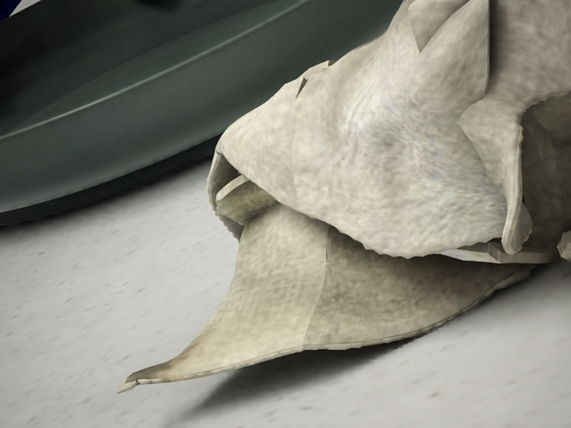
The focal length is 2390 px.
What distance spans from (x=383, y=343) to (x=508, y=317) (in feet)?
0.11

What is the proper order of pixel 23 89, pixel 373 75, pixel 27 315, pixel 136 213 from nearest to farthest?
pixel 373 75 < pixel 27 315 < pixel 136 213 < pixel 23 89

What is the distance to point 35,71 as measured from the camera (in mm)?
954

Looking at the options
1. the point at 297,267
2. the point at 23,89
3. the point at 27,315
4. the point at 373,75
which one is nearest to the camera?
the point at 373,75

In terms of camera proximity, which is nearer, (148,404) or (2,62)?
(148,404)

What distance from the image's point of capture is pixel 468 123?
492 mm

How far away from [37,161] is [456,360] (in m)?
0.27

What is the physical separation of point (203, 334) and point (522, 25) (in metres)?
0.12

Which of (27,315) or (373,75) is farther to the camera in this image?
(27,315)

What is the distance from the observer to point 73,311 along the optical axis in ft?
2.21

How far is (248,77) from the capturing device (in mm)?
745

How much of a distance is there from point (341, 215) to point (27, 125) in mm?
395

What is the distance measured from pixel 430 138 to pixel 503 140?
0.062ft

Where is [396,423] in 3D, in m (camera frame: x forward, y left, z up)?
(0.496, -0.023, -0.044)

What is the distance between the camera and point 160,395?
0.57m

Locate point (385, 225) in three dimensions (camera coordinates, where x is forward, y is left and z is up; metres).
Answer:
(0.525, -0.022, -0.002)

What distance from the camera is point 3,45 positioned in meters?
0.96

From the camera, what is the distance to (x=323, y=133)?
0.53 meters

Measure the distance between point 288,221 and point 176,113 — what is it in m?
0.18

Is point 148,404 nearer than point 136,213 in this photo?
Yes

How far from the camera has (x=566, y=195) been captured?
0.55 meters

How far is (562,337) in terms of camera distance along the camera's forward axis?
19.76 inches

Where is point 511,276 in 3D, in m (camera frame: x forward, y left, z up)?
(0.542, -0.051, -0.014)
